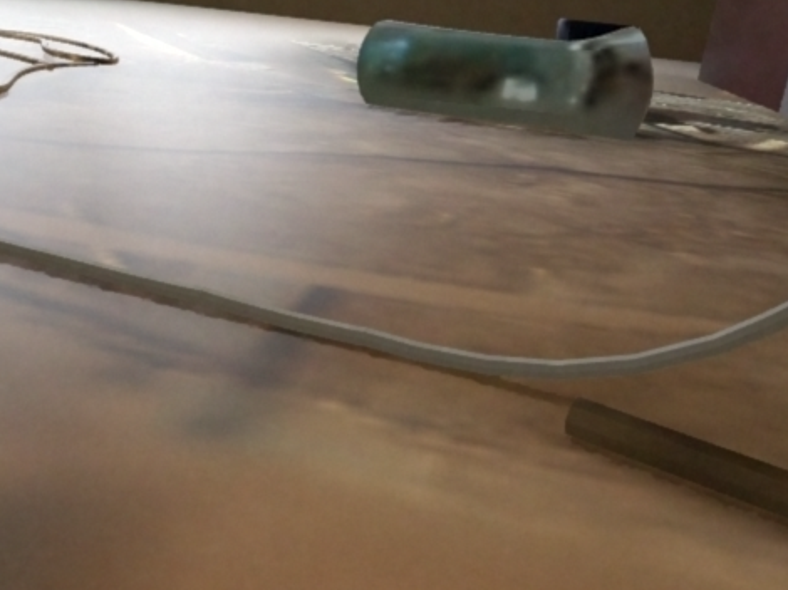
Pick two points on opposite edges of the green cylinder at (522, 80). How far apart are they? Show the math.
Real size ≈ 23.2 cm
Edges: (357, 76), (653, 84)
Apparent size = sqrt((653 - 357)^2 + (84 - 76)^2) = 296 px
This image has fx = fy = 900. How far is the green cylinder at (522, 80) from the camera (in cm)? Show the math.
Depth = focal length * real size / apparent size = 900 * 23.2 / 296 = 70.5 cm
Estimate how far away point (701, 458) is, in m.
0.170
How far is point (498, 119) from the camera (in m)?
0.727
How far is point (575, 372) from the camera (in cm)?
20.3
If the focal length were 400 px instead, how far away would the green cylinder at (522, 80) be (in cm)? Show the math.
Depth = focal length * real size / apparent size = 400 * 23.2 / 296 = 31.4 cm
